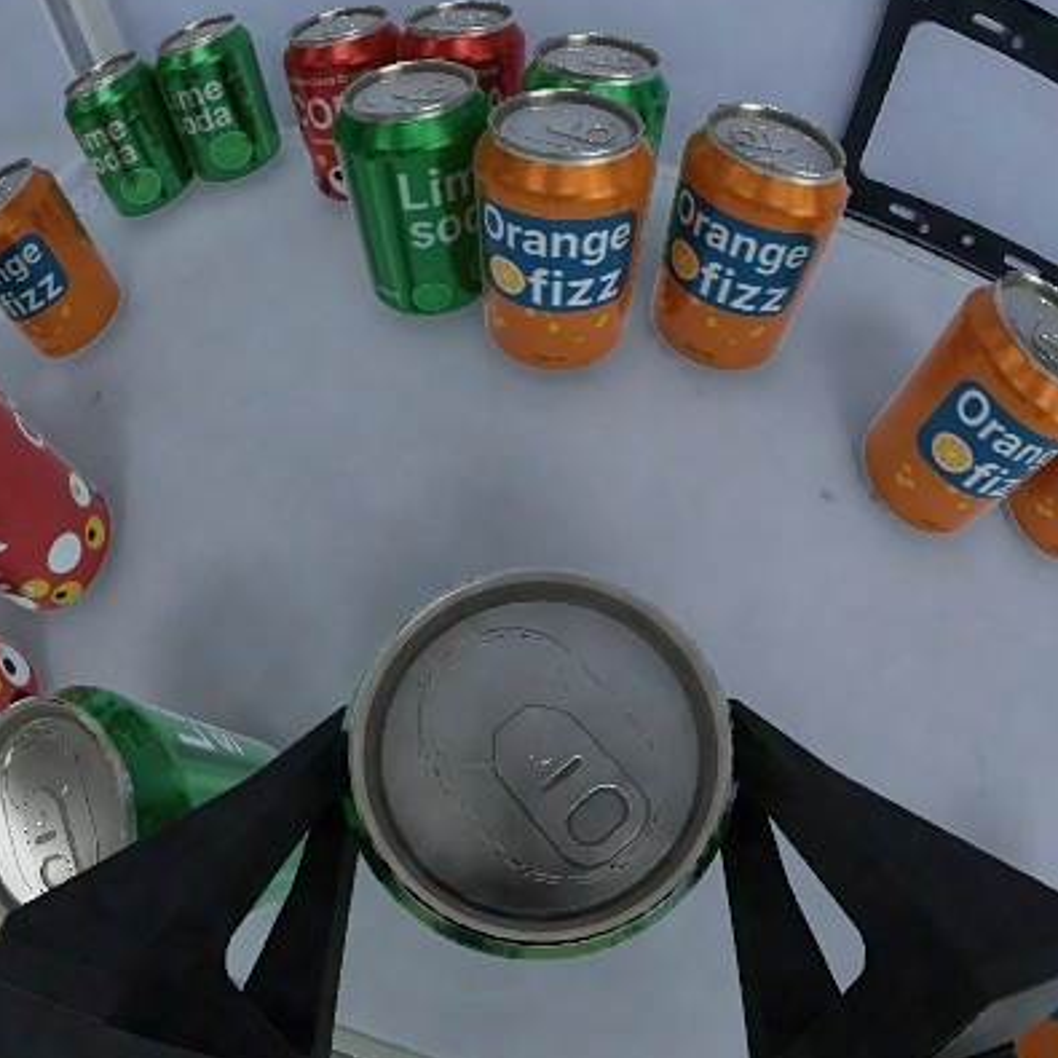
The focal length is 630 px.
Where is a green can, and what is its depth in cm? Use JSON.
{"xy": [483, 743], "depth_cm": 8.8}
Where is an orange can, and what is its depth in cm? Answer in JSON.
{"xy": [22, 274], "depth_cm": 21.1}
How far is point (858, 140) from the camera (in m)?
0.291
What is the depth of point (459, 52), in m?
0.214
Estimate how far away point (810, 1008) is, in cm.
8.0
